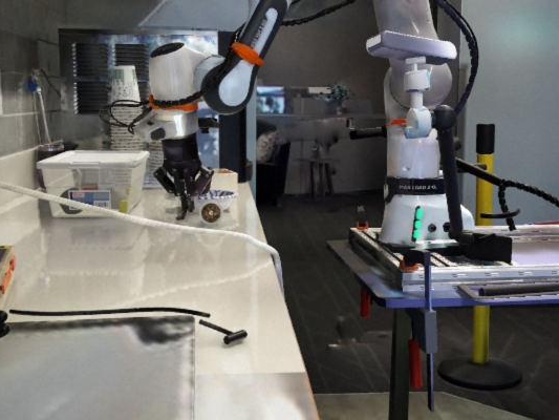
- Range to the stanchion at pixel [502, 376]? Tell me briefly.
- Depth: 2.98 meters.
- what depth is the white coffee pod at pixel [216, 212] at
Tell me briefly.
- Close to 1.56 meters.
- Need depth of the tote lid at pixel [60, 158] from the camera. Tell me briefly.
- Approximately 1.77 meters.
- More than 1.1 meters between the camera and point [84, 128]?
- Yep.
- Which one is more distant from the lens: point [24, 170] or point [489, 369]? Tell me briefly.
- Point [489, 369] lies farther out.
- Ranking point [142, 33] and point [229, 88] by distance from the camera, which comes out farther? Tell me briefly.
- Point [142, 33] is the farther one.
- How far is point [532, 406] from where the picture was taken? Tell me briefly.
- Roughly 2.78 meters from the viewpoint.
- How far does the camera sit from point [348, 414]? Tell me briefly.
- It's roughly 2.72 meters from the lens.
